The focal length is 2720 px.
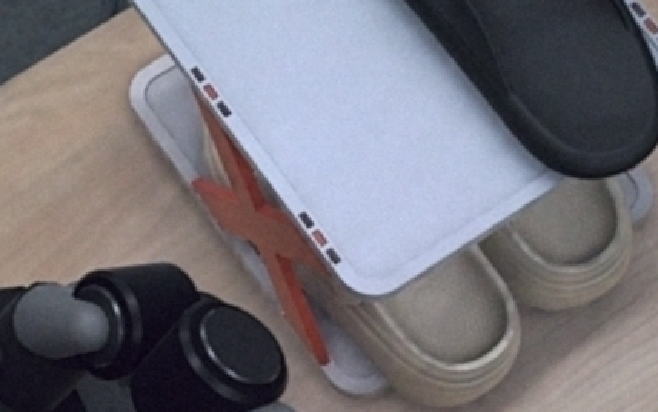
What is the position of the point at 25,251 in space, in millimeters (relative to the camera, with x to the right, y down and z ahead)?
(-189, 28, 1686)

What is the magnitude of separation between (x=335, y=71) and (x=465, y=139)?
84 mm

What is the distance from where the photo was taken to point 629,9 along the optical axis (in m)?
1.546

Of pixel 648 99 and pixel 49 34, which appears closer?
pixel 648 99

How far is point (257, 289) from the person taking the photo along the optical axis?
5.512ft

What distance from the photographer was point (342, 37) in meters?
1.559

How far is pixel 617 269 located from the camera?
5.383 feet

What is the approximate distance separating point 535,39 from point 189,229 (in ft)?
0.919

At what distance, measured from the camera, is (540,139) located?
1.508 metres

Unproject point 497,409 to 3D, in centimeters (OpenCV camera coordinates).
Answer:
(10.2, 12.4, 165.3)

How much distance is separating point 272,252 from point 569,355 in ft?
0.668

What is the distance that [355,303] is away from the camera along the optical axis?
1.605m

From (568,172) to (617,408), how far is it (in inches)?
8.18

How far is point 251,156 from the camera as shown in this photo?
152.5 cm

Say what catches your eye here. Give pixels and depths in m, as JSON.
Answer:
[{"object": "black flip flop", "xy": [511, 3], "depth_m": 1.546}]

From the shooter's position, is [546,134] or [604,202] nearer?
[546,134]

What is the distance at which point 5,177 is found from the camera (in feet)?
5.596
